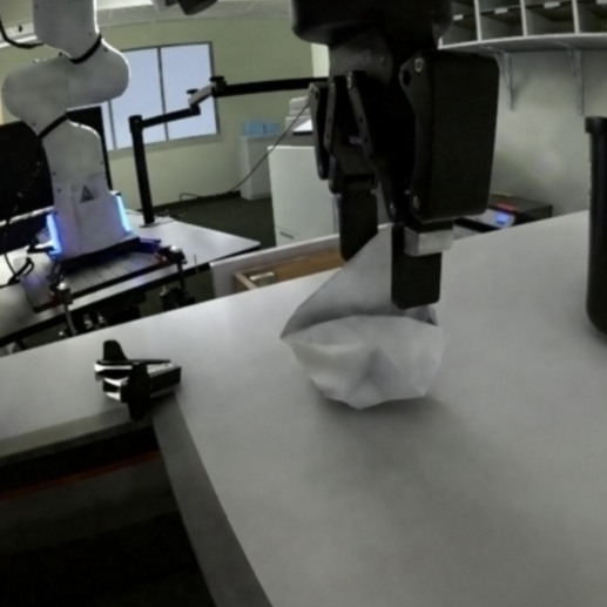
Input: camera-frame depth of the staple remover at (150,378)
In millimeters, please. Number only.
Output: 240
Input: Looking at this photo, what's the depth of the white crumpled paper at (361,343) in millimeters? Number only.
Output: 200
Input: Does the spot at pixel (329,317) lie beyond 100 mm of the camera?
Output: yes
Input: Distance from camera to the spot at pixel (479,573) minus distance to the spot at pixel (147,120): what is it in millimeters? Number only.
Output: -821
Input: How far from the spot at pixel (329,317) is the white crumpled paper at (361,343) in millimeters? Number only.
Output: 24
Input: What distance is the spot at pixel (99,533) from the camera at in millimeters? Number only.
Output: 324
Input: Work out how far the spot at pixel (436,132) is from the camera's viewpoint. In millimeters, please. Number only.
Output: 118
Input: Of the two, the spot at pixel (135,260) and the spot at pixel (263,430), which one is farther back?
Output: spot at pixel (135,260)
